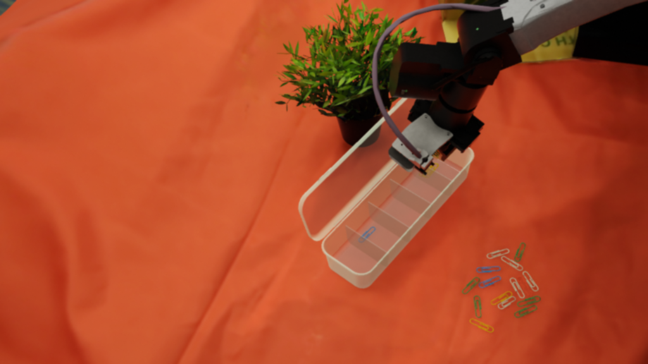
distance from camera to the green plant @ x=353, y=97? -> 1.129 m
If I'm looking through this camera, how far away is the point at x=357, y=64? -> 1.138 m
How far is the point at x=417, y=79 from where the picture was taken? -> 0.969 m
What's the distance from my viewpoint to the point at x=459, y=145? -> 1.057 m
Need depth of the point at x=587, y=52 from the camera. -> 1.323 m
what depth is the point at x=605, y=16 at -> 1.319 m
